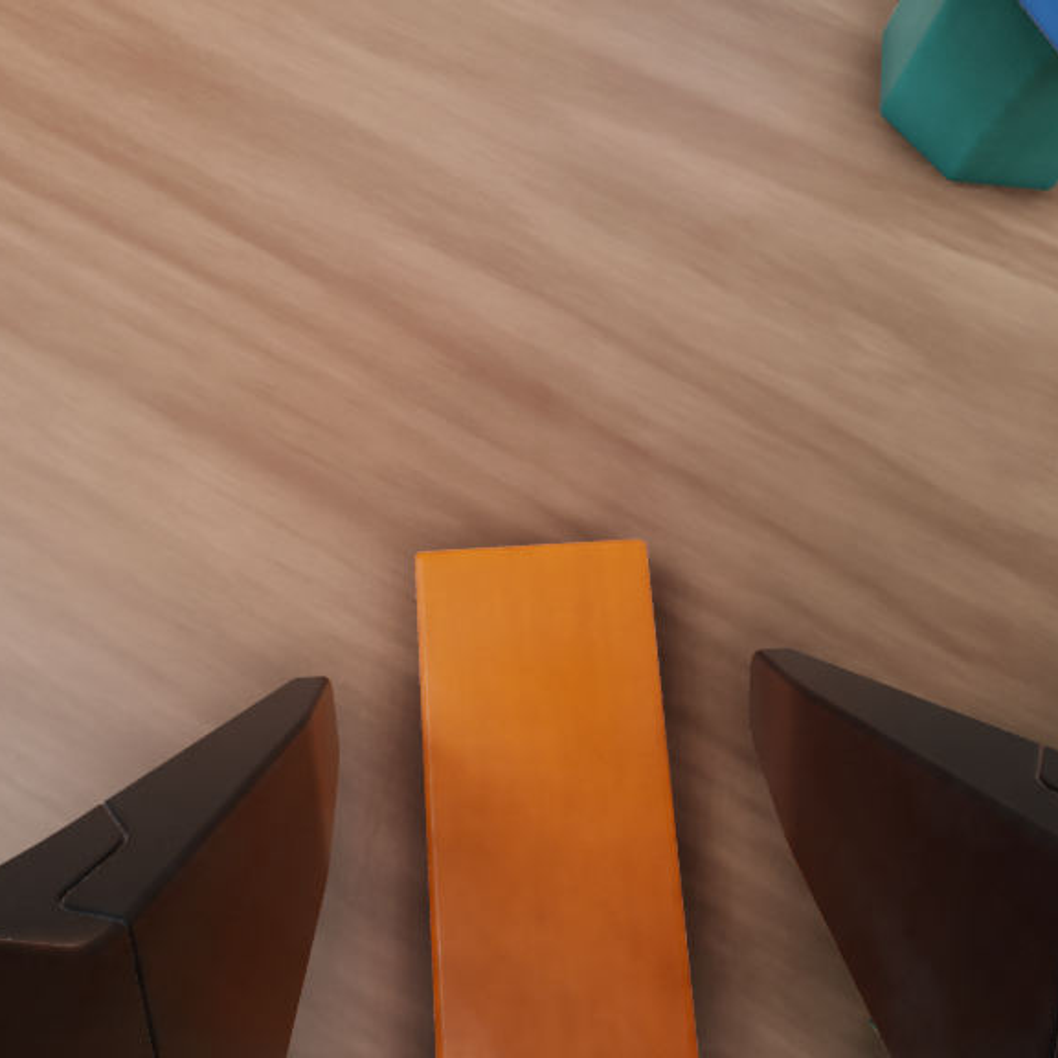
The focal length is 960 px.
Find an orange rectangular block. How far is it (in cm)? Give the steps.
Pixel: (566, 968)
Opposite edges: (426, 809), (672, 798)
Size in pixels = √((672 - 426)² + (809 - 798)²) = 246 px
Physical size ≈ 2.7 cm
Depth = focal length · physical size / size in pixels = 960 · 2.7 / 246 = 10.5 cm
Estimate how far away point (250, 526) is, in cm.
13.1
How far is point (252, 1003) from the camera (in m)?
0.08
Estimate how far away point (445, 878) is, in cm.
10.4
